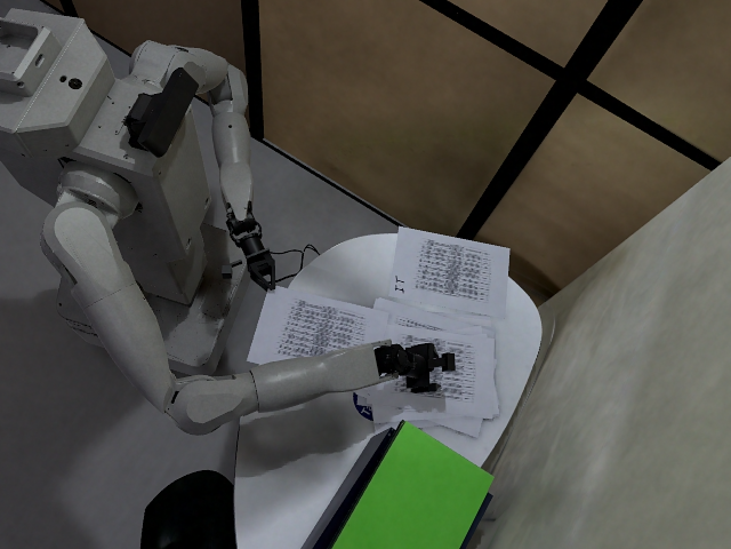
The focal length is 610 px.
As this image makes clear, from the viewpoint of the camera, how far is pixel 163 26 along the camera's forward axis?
2348mm

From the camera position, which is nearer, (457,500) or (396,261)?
(457,500)

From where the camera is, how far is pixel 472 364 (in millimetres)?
1615

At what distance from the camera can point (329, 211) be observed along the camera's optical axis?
8.363 ft

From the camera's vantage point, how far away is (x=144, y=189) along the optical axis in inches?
48.34

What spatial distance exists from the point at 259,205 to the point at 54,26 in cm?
138.3

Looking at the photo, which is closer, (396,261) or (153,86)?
(153,86)

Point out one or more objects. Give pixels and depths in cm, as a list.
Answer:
- dark navy box (327, 531): 119.5 cm
- green folder (411, 469): 124.0 cm
- printed sheet (444, 267): 171.6 cm

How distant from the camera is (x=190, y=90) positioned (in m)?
1.136

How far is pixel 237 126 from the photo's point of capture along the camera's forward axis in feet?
5.618

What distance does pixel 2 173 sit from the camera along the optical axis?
2.416 metres

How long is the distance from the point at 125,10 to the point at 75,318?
50.56 inches

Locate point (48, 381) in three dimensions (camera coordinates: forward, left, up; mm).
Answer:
(2160, 1125, -379)

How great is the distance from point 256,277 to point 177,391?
17.48 inches

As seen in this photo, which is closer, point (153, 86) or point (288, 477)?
point (153, 86)

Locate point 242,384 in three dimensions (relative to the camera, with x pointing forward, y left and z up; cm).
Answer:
(127.0, 25.6, -23.0)

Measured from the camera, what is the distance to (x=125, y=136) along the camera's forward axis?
3.866 feet

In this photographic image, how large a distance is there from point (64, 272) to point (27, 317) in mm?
1191
